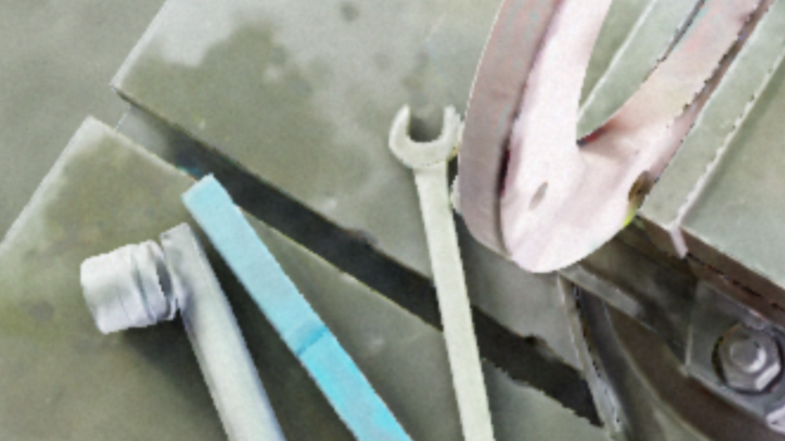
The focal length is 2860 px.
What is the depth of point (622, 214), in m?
1.22
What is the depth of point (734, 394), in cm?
126.8
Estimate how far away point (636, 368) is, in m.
1.32
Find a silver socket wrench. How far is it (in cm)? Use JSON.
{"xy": [207, 311], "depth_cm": 137.5}
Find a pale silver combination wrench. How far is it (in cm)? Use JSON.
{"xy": [463, 356], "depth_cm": 135.9}
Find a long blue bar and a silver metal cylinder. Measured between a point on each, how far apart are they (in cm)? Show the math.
Long blue bar: pixel (240, 243), depth ≈ 138.0 cm
Silver metal cylinder: pixel (129, 271), depth ≈ 137.1 cm
Gap across the image ≈ 5.4 cm
Depth gap = 138.0 - 137.1 = 0.9 cm
Straight-line distance = √(gap across the image² + depth gap²) = √(5.4² + 0.9²) = 5.5 cm
